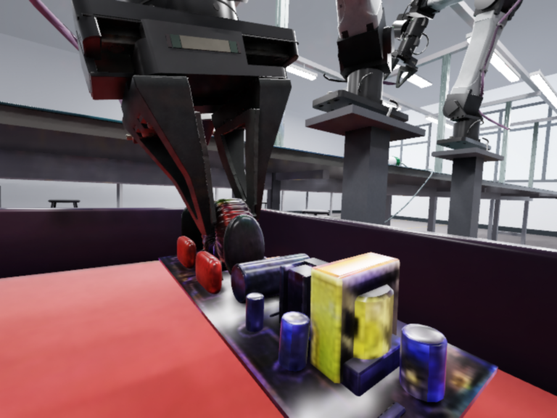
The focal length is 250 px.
What's the z-distance of the spot at pixel (30, 265) from the camera? I need it in cm. Round it. Digits only.
33
Give the depth of the spot at pixel (210, 197) relative to the camera. I need it in cm. Round it. Digits only.
13
Estimate the distance between the camera and the spot at pixel (161, 128). I need it in cm. Round it. Digits only.
11
